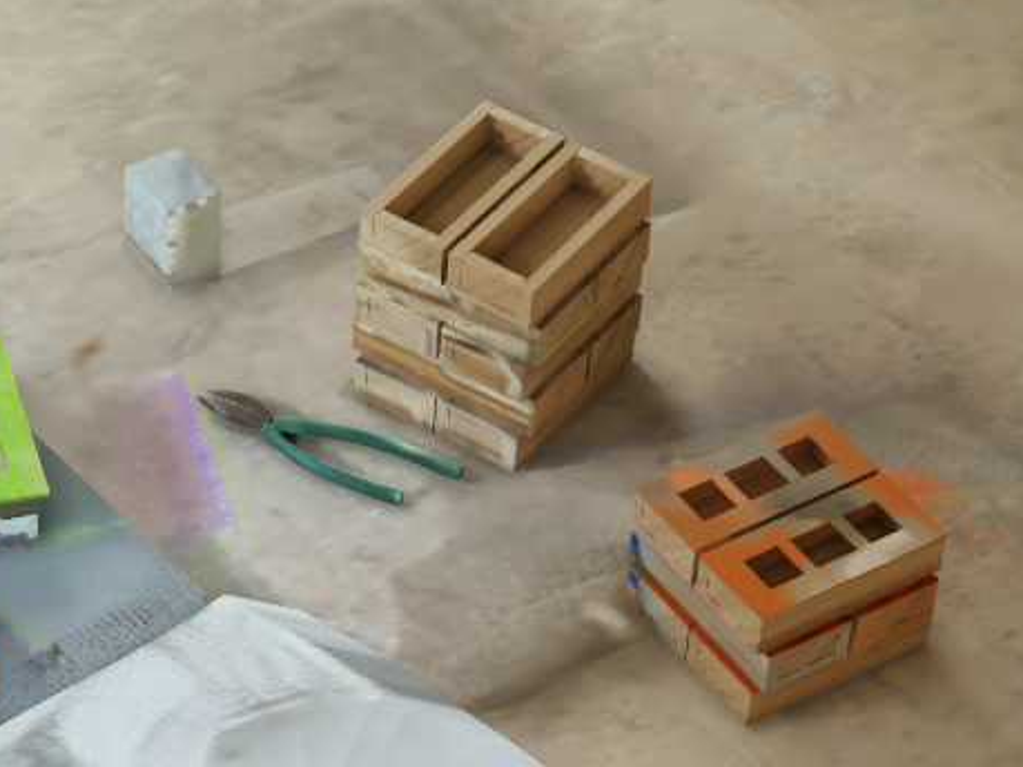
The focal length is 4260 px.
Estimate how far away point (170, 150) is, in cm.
366.4
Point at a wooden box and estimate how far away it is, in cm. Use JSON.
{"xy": [578, 306], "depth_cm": 345.8}
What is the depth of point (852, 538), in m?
3.312
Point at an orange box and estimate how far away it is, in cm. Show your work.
Position in the image: (799, 594)
Endpoints: (715, 611), (925, 512)
Size in the image = √((925 − 715)² + (611 − 512)²) = 232 px
Physical size ≈ 18.8 cm
Distance = focal length × physical size / size in the image = 4260 × 18.8 / 232 = 345.2 cm
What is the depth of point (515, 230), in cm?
347.9
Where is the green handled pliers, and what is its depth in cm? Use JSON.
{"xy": [246, 411], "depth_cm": 353.5}
